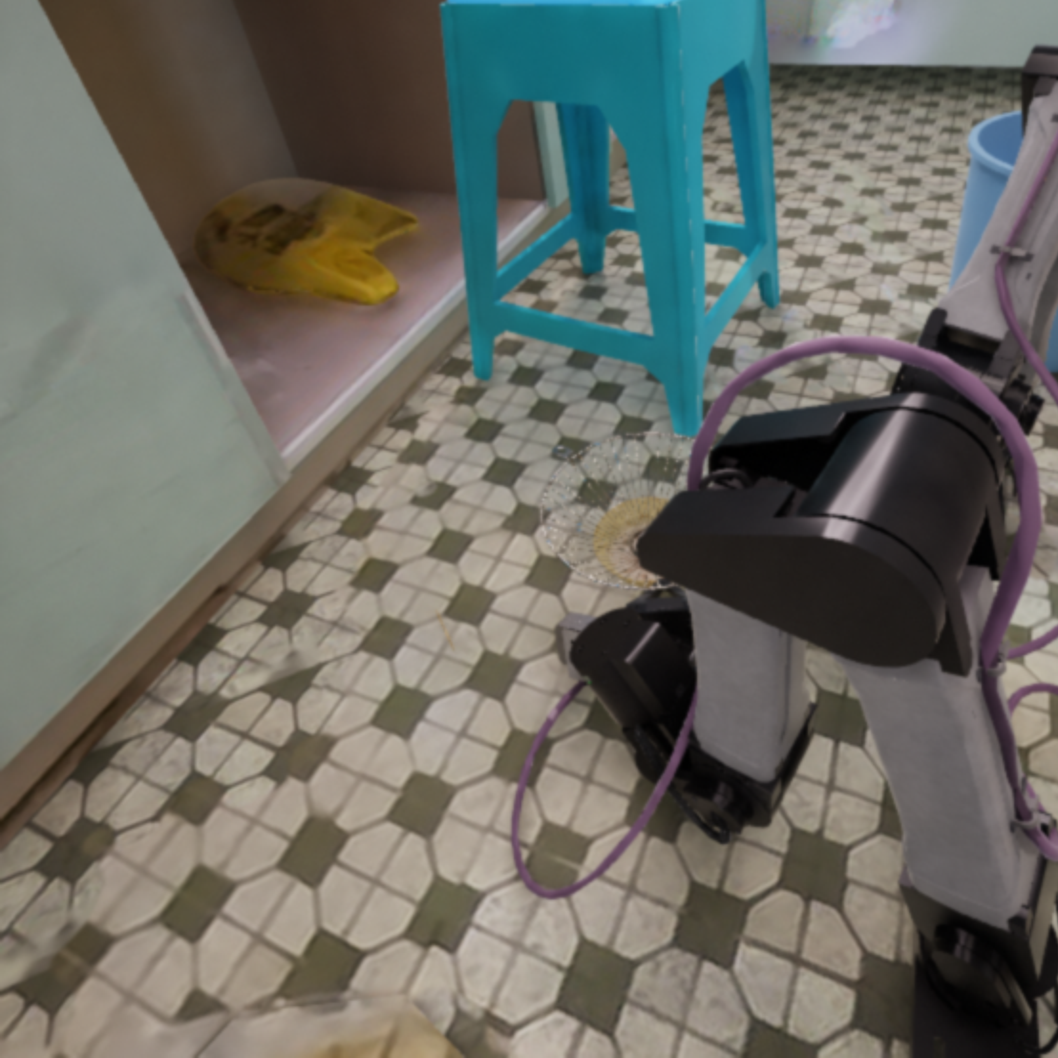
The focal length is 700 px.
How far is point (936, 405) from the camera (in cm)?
27.6
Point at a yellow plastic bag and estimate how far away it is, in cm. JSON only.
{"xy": [291, 254], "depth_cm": 104.2}
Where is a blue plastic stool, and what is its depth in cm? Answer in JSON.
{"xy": [675, 12], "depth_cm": 63.9}
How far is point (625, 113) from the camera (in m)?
0.705
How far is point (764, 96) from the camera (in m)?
0.884
